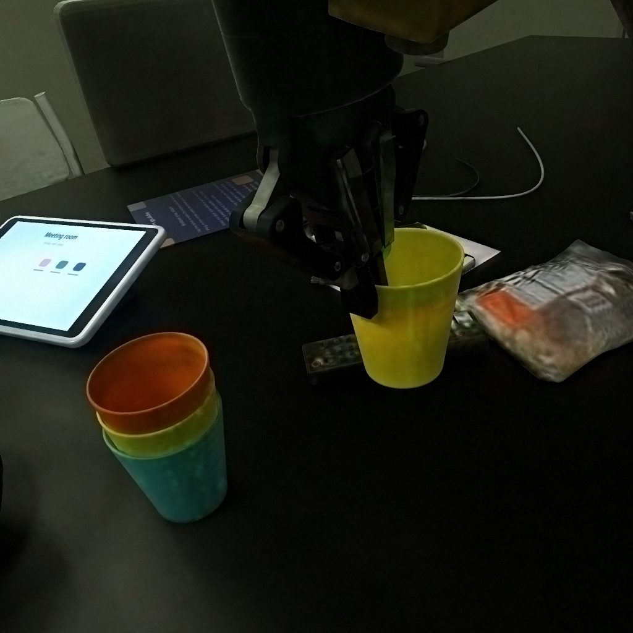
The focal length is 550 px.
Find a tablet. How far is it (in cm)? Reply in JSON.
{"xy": [64, 305], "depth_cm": 59.7}
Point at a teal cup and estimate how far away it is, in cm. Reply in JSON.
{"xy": [180, 473], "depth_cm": 35.8}
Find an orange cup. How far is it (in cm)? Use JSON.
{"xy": [138, 371], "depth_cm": 39.0}
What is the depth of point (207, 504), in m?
0.393
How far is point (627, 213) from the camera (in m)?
0.715
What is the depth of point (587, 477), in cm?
39.2
